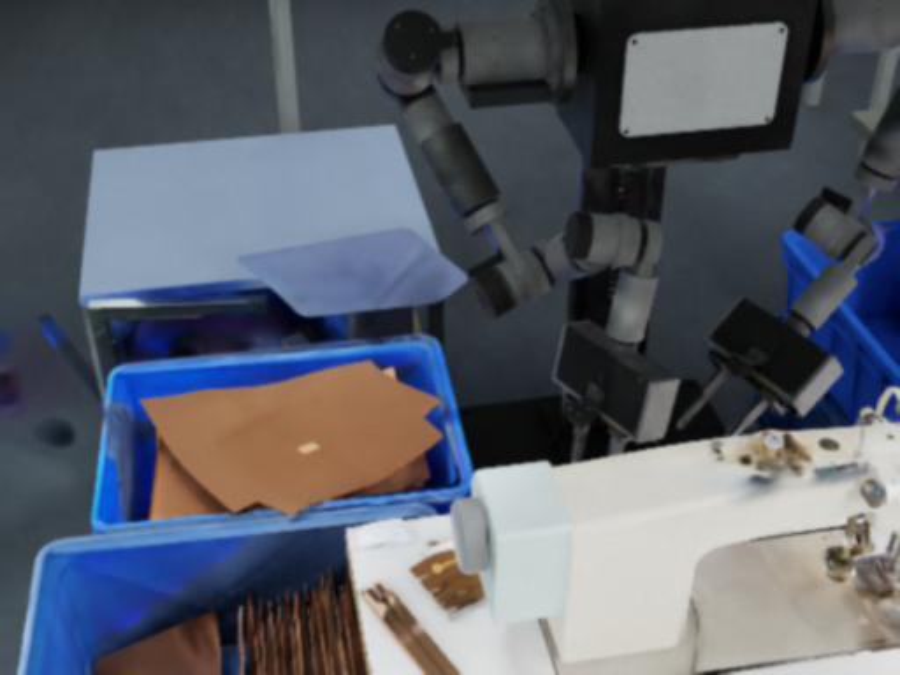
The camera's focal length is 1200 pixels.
1. real length of the grey sewing machine handwheel (m)?
0.08 meters.
2. Tell me how far into the scene the brown zipper at (463,591) sits, measured from the camera. (Unit: m)
About 1.37 meters from the camera.
3. Quick one: depth of the brown panel at (310,420) (m)?
1.77 meters, roughly.
